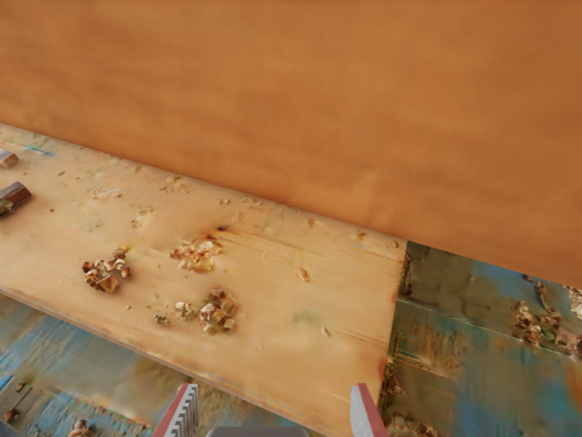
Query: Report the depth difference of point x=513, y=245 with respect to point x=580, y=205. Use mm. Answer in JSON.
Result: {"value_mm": 55}
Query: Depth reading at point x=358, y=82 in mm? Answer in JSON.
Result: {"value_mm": 257}
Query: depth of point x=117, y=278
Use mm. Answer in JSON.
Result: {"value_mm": 325}
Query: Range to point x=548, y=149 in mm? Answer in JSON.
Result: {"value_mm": 242}
